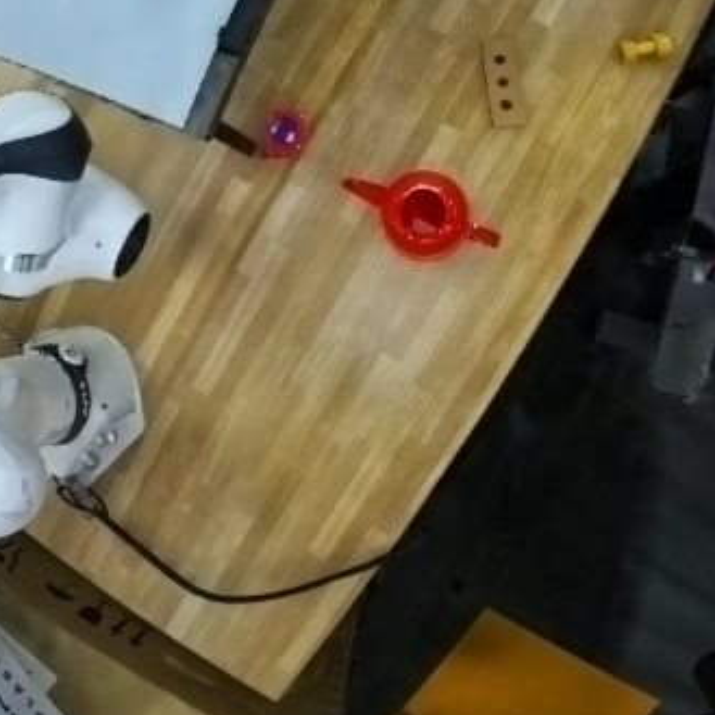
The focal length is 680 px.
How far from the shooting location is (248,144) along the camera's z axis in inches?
31.50

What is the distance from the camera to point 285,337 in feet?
2.811

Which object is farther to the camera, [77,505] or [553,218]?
[77,505]

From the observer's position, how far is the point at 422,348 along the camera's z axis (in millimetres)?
838

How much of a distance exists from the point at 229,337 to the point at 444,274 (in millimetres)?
286

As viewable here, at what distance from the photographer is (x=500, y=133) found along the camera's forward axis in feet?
2.604

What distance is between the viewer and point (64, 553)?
0.940m

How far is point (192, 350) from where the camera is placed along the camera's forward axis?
0.874 meters

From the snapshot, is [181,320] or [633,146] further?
[181,320]

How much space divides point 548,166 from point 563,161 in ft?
0.067

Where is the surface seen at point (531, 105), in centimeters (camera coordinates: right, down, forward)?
(21.8, -31.1, 78.4)

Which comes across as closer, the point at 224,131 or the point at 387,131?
the point at 224,131

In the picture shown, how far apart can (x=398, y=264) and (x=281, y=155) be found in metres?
0.198

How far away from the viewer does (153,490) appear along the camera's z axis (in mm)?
906

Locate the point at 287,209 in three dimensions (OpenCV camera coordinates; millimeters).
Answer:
(-87, -186, 837)

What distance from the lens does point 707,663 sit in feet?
1.357

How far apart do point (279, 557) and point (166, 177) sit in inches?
21.01
